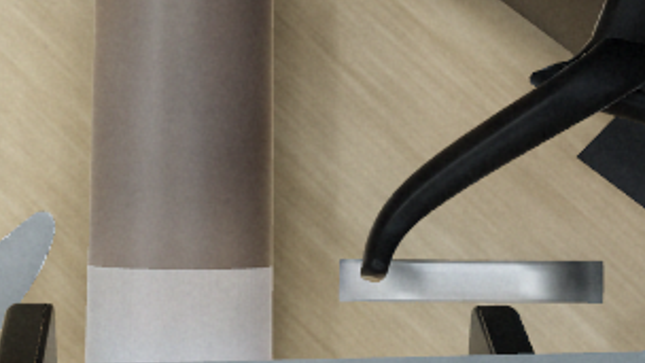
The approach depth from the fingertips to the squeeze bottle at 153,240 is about 96 mm.
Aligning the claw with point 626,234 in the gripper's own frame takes 109 mm to the right and 51 mm down.
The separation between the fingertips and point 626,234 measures 184 mm.
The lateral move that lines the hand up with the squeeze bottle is 22 mm to the left.
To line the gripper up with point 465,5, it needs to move 65 mm to the right.
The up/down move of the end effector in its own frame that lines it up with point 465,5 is 8 mm up.
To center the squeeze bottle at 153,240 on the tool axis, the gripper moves 22 mm to the left and 31 mm down.
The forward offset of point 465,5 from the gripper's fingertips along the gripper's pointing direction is 167 mm.
